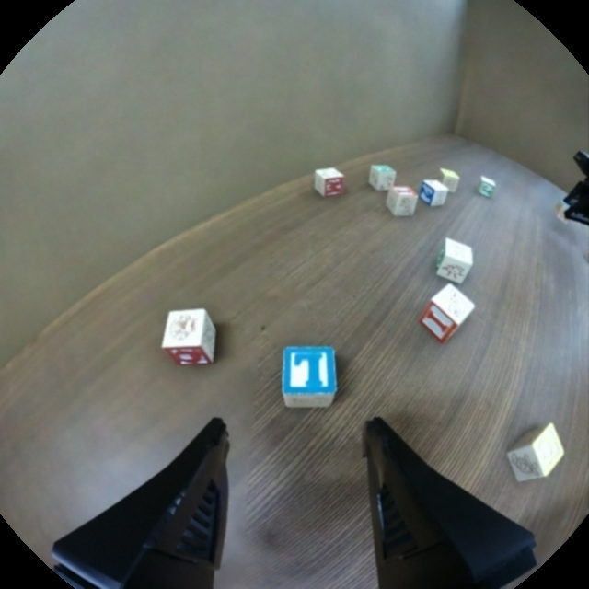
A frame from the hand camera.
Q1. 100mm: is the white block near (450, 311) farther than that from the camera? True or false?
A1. True.

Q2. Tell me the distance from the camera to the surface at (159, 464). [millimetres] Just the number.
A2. 126

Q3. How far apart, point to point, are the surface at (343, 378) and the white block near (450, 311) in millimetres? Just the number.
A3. 95

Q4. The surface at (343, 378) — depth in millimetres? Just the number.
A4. 168

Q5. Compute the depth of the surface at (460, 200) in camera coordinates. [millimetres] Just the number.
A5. 344

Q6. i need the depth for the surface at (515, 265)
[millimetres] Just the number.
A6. 241

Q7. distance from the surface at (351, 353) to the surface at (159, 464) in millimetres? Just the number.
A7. 159

